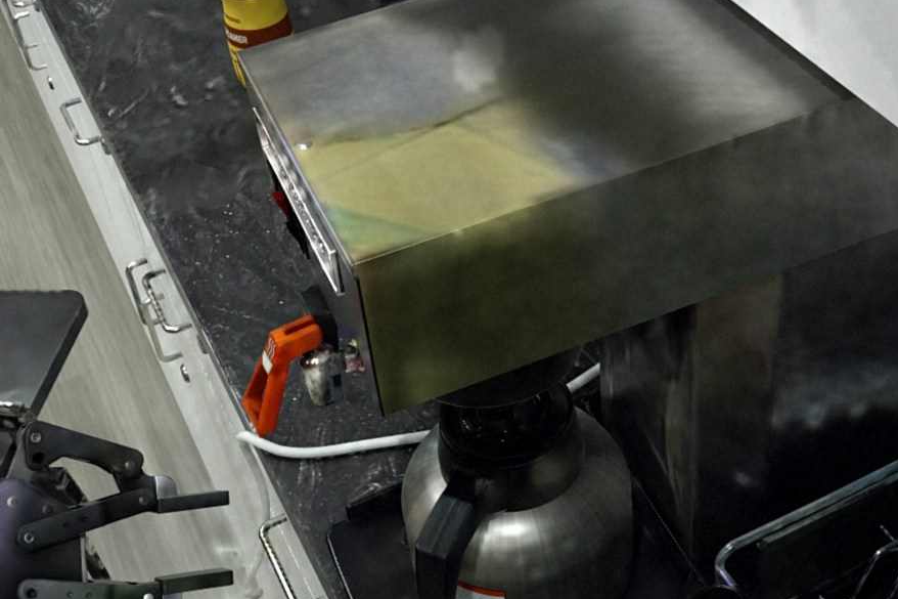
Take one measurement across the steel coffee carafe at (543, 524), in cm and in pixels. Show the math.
Real size ≈ 15.6 cm
Opposite edges: (408, 540), (632, 515)
Size in the image = √((632 − 408)² + (540 − 515)²) = 225 px
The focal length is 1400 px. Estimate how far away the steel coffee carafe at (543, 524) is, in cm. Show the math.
Depth = focal length × real size / size in the image = 1400 × 15.6 / 225 = 97.1 cm
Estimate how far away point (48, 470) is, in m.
1.269
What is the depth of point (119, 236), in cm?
213.0
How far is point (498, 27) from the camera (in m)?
0.817
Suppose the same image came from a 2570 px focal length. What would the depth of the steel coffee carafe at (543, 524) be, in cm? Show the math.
Depth = focal length × real size / size in the image = 2570 × 15.6 / 225 = 178.2 cm
